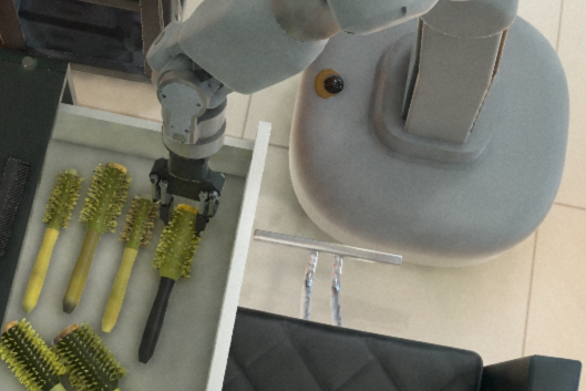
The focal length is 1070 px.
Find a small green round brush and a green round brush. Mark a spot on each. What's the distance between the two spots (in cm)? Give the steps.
Small green round brush: at (70, 175), depth: about 143.5 cm
Green round brush: at (184, 236), depth: about 139.6 cm
Offset across the image: about 17.5 cm
Depth offset = 143.5 - 139.6 = 3.9 cm
Straight-line distance = sqrt(offset across the image^2 + depth offset^2) = sqrt(17.5^2 + 3.9^2) = 17.9 cm
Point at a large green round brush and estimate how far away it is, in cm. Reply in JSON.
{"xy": [101, 380], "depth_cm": 134.2}
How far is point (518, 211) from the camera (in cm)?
211.6
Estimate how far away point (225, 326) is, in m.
1.259
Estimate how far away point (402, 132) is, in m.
2.053
